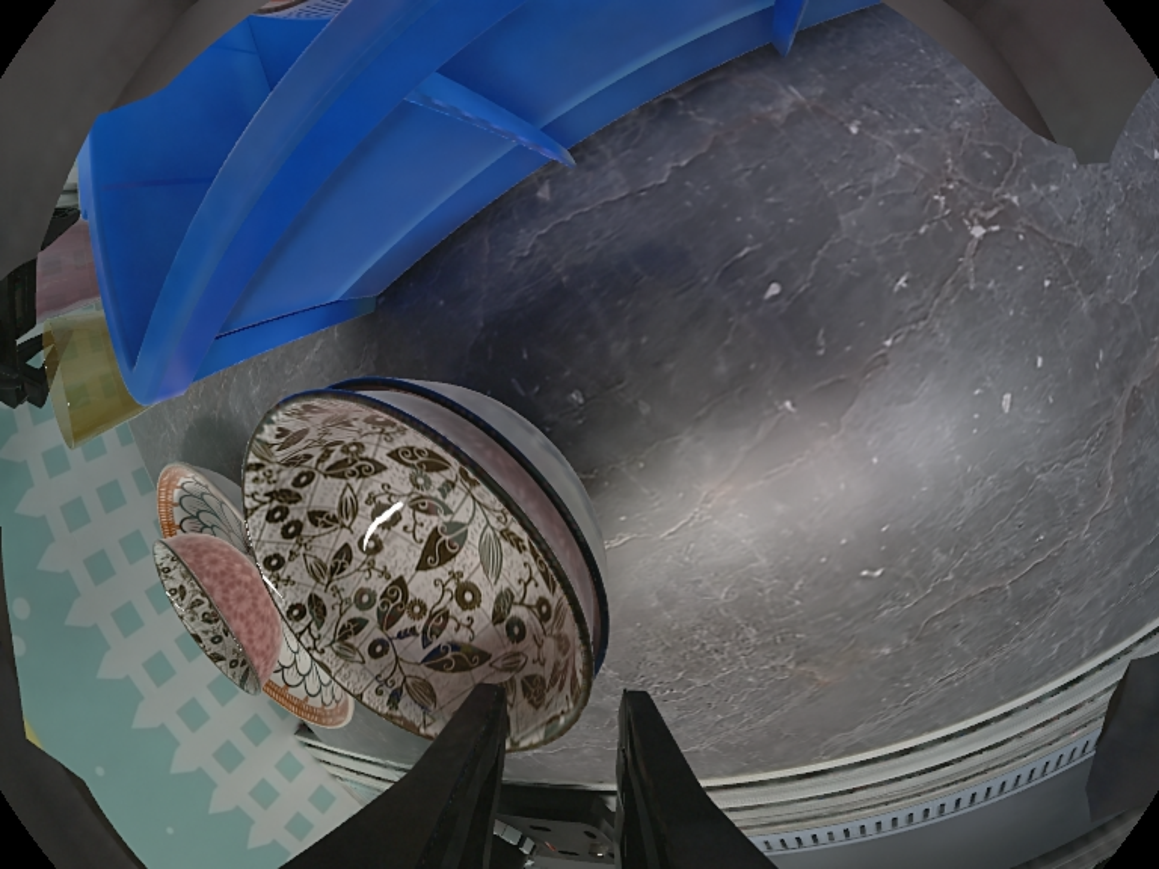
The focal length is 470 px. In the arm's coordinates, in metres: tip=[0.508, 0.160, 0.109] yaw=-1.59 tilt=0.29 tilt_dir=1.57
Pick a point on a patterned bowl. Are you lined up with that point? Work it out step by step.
Patterned bowl: at (245, 637)
Spot straight below the gripper: (577, 674)
Gap right in the picture ≈ -0.192 m
Gap up in the picture ≈ -0.095 m (as if seen from straight overhead; perspective puts the point's pixel above the landing spot)
Picture right, in the arm's axes = (cos(yaw), sin(yaw)) = (cos(-1.59), sin(-1.59)) = (-0.019, -1.000)
Picture up, in the arm's axes = (-sin(yaw), cos(yaw)) = (1.000, -0.019)
Move = gap right · picture right + gap up · picture up = -0.192 · (-0.019, -1.000) + (-0.095) · (1.000, -0.019) = (-0.091, 0.194) m
Target = tip + move = (0.508, 0.160) + (-0.091, 0.194) = (0.417, 0.354) m
Distance to move = √((-0.091)² + 0.194²) = 0.214 m
Lined up (within 0.02 m)? 0.214 ≥ 0.02, so no
